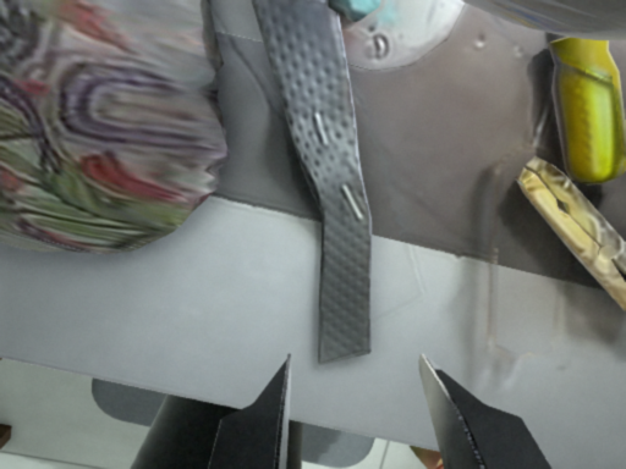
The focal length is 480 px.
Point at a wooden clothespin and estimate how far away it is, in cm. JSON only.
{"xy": [577, 225], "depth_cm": 16.5}
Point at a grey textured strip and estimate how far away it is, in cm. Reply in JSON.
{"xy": [346, 283], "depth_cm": 17.9}
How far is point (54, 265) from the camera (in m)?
0.182
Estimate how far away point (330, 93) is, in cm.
16.1
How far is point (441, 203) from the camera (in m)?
0.174
